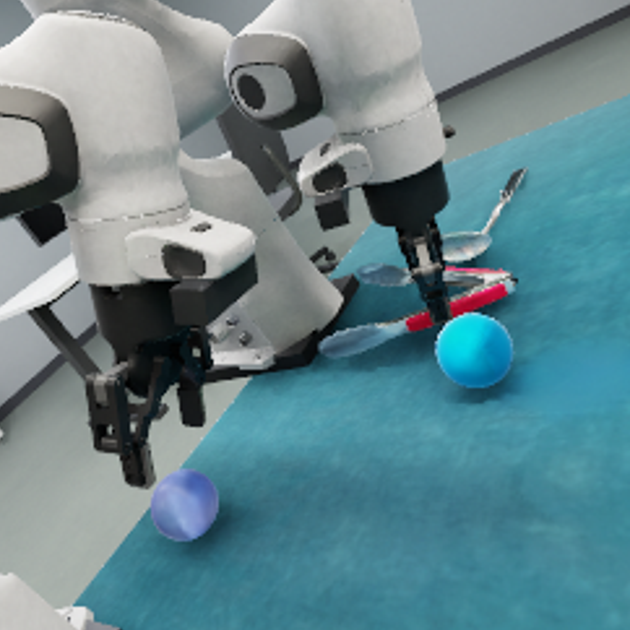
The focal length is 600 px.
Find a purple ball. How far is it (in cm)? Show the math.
Pixel: (180, 516)
Edge pixels: (184, 469), (184, 541)
Size in the image = 541 - 469 = 72 px
Physical size ~ 6.0 cm
Depth = focal length * physical size / size in the image = 600 * 6.0 / 72 = 50.0 cm
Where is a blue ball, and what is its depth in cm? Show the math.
Pixel: (477, 342)
Edge pixels: (438, 350), (512, 350)
Size in the image = 512 - 438 = 74 px
Physical size ~ 5.8 cm
Depth = focal length * physical size / size in the image = 600 * 5.8 / 74 = 47.0 cm
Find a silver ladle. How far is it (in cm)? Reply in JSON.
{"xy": [456, 246], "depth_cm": 68.2}
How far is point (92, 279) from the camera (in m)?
0.42
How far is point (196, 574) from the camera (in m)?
0.50
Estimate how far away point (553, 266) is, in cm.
61.0
